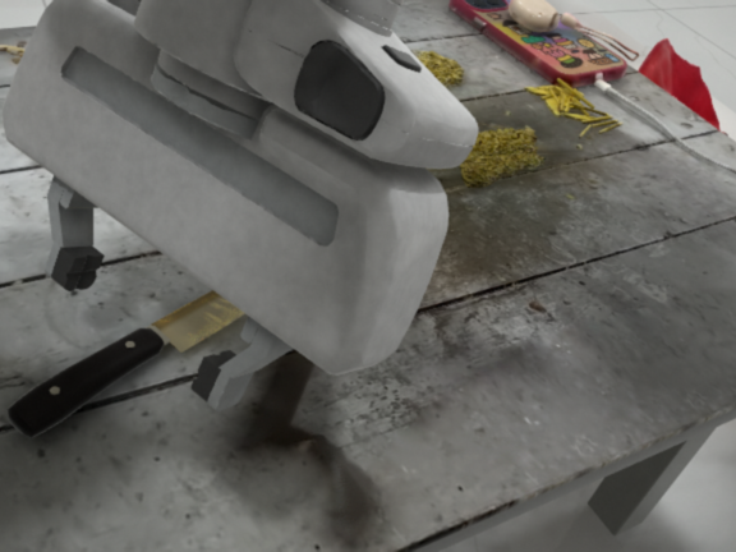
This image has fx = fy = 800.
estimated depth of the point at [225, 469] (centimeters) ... 33
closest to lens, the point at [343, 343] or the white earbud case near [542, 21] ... point at [343, 343]
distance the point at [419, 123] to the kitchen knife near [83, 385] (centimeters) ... 18
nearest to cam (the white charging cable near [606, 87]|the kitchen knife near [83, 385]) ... kitchen knife
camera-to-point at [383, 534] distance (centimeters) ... 32
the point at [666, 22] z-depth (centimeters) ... 163
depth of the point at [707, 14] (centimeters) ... 170
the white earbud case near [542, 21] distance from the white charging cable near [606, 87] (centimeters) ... 8
